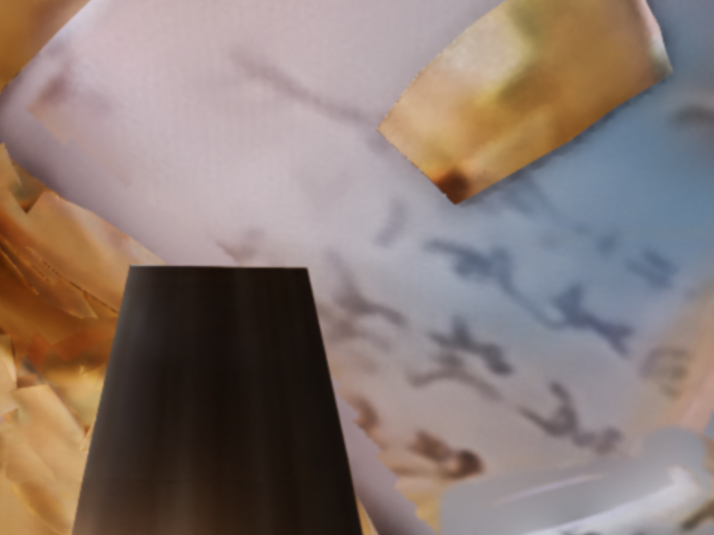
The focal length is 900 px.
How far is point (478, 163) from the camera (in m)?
0.174
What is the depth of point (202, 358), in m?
0.076
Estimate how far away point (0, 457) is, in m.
0.168
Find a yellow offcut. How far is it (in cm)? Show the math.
Pixel: (583, 35)
Opposite edges: (483, 16), (565, 142)
Span in the image = sqrt((565 - 483)^2 + (142 - 16)^2) = 150 px
True span: about 2.9 cm
Depth = focal length * true span / span in the image = 900 * 2.9 / 150 = 17.4 cm
